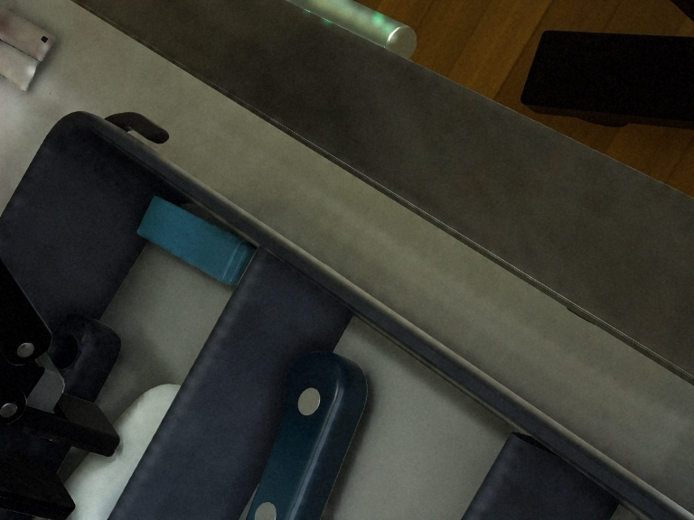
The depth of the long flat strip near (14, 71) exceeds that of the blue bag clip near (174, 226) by 139 mm.
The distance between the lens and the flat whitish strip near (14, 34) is 581 mm.
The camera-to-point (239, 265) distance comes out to 405 mm.
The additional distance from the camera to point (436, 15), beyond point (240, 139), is 923 mm.
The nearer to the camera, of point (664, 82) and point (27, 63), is point (27, 63).
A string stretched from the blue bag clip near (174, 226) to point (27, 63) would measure 172 mm.
